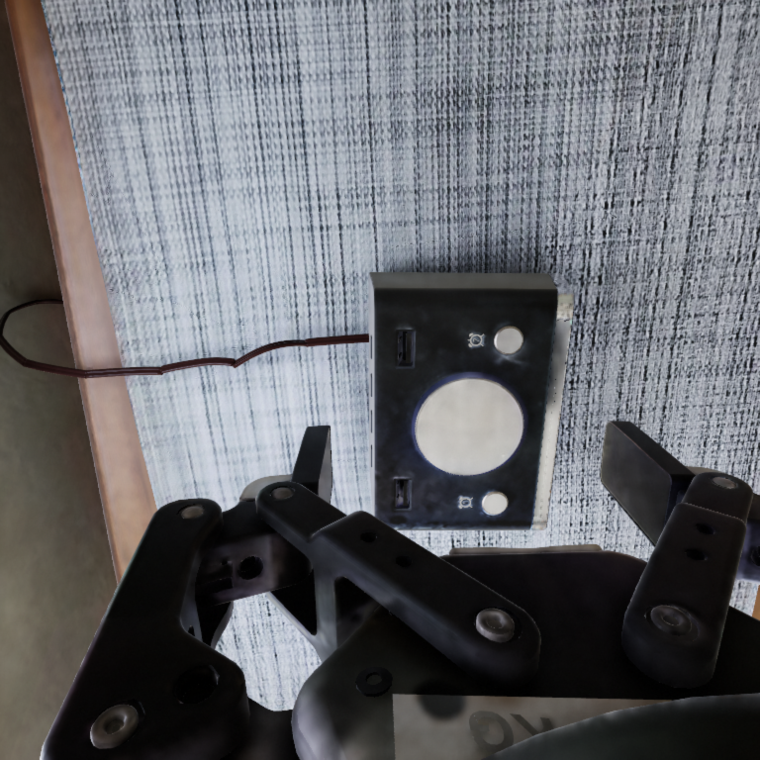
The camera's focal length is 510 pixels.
**Given the gripper's current pointing direction, how far ahead of the fingertips is the small black box seen at column 436, row 340?**
0.016 meters

**What's the left-right and up-down distance between where the gripper is pointing and the small black box seen at column 436, row 340?**
left: 0.007 meters; up: 0.028 meters

**Compared with the jaws, is the point at column 216, row 159 on the left or the right?**
left

**In the end effector's frame, what displacement reaches the point at column 488, row 264?**
right: 0.024 meters; up: 0.048 meters; forward: 0.082 meters

**Would the hand remain short of the power cord seen at column 94, row 374 following a 0.1 meters forward move along its axis? Write 1 for yes and 0 for no.**
0

**Find the left/right offset of the power cord seen at column 94, row 374 relative to the tips of the gripper.**
left: 0.164 meters

**How far past the fingertips, in the pointing direction, is the point at column 216, row 159?**
0.082 meters

**find the forward offset of the point at column 484, row 110 from the fingertips along the gripper's axis**
0.082 meters

